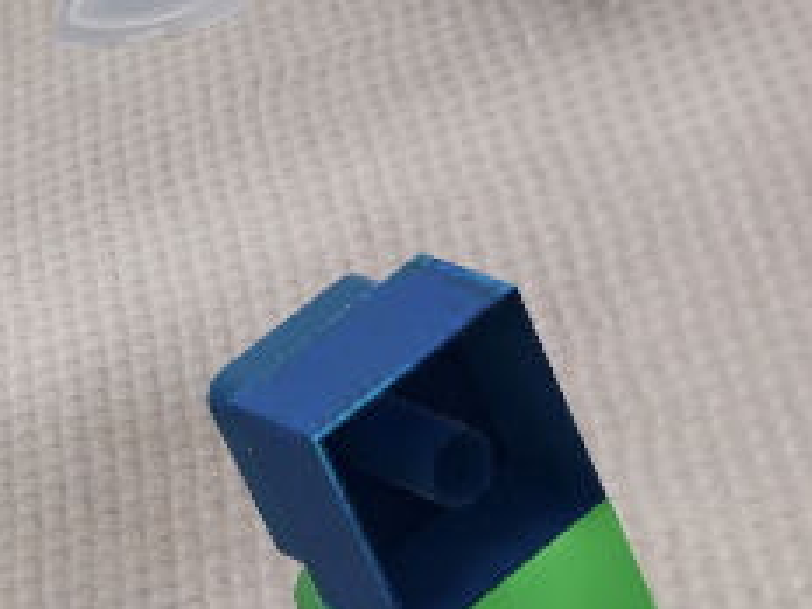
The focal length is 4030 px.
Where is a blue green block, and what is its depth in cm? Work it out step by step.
Location: (397, 495)
Edge pixels: (308, 302), (514, 571)
Size in pixels = √((514 - 308)² + (571 - 302)²) = 339 px
Real size ≈ 8.2 cm
Depth = focal length · real size / size in pixels = 4030 · 8.2 / 339 = 97.5 cm
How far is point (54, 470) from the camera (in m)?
1.211
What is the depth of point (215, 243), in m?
1.283
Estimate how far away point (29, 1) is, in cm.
149.7
